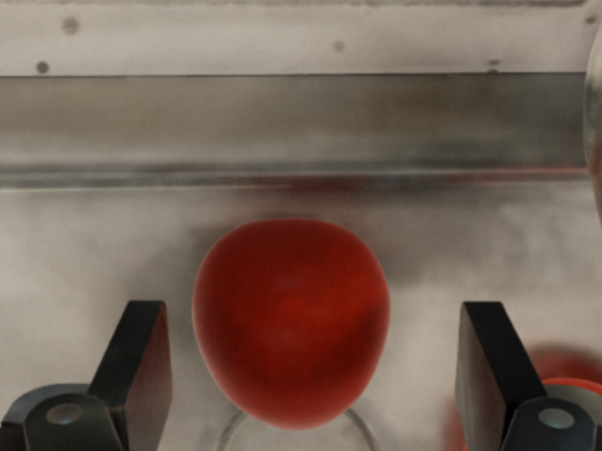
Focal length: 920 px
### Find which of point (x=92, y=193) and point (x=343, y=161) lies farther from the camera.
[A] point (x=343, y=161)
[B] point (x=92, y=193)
B

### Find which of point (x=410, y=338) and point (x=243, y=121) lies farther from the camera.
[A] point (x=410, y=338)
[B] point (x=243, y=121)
A

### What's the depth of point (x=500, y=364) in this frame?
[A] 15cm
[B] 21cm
A

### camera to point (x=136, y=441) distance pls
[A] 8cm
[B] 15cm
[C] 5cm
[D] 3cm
B

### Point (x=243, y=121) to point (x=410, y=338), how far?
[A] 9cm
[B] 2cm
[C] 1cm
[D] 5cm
A

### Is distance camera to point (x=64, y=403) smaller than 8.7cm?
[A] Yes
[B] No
B

